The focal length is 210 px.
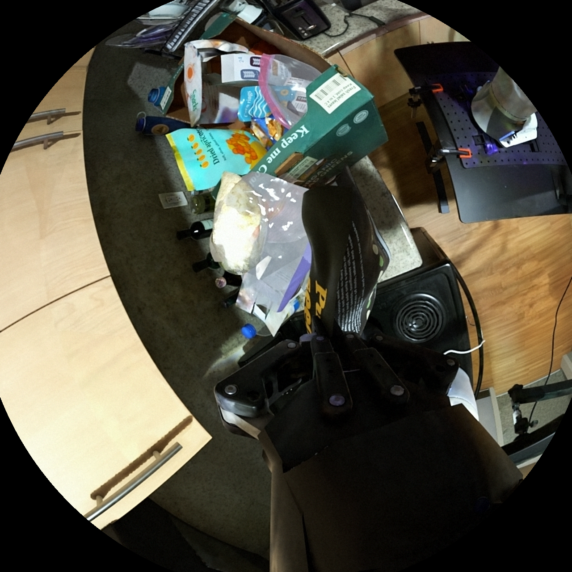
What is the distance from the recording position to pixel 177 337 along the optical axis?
56.4 cm

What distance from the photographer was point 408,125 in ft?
3.070

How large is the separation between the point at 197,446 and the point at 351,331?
297 millimetres

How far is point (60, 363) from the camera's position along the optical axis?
144 millimetres

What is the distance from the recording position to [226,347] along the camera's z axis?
677 millimetres

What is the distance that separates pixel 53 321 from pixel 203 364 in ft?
1.604

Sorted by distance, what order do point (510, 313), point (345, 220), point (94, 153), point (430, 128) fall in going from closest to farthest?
point (345, 220) → point (94, 153) → point (430, 128) → point (510, 313)

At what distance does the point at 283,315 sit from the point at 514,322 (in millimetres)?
1831

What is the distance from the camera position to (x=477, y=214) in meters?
0.396

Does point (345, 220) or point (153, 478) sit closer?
point (345, 220)

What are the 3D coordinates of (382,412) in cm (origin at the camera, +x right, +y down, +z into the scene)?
(3.8, 4.9, 6.6)

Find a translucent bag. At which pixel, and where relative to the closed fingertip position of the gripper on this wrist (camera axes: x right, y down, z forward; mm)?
[250,210], offset (-93, -166, 183)

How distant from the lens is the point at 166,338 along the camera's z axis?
1.765 ft

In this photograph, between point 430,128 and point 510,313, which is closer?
point 430,128

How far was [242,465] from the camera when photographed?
1.728 ft

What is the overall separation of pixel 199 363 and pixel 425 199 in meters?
1.510

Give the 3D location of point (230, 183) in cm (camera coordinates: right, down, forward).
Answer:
(-10.1, -18.7, 34.7)

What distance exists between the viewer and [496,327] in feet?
3.383
